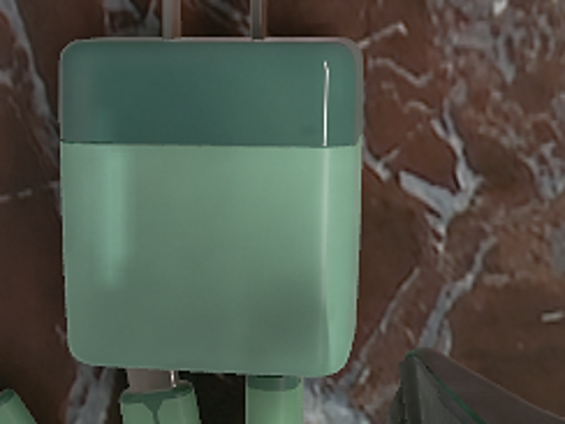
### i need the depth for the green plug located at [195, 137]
~16.6cm.

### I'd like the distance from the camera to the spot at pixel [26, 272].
~20.3cm.

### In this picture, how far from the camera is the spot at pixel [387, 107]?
~19.0cm.

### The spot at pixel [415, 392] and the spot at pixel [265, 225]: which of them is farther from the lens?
The spot at pixel [265, 225].

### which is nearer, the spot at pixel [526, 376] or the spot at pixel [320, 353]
The spot at pixel [320, 353].

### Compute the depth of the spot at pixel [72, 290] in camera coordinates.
~17.3cm.

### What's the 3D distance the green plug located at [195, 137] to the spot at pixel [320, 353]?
~3.4cm.

